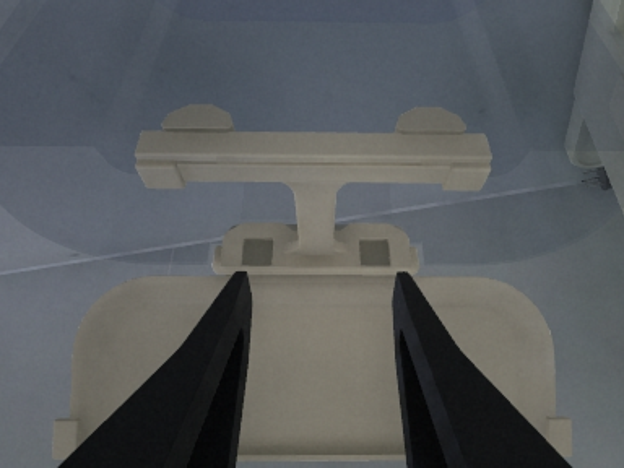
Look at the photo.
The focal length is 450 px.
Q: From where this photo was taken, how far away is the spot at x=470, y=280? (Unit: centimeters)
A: About 17.1 centimeters.
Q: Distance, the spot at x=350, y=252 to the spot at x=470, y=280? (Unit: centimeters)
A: About 4.9 centimeters.
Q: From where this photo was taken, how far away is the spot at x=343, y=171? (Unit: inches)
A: About 4.6 inches.
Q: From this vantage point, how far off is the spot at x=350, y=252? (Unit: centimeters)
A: About 16.5 centimeters.
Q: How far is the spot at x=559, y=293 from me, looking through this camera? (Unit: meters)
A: About 0.438 meters.
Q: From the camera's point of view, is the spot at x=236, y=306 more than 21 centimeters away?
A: Nope.
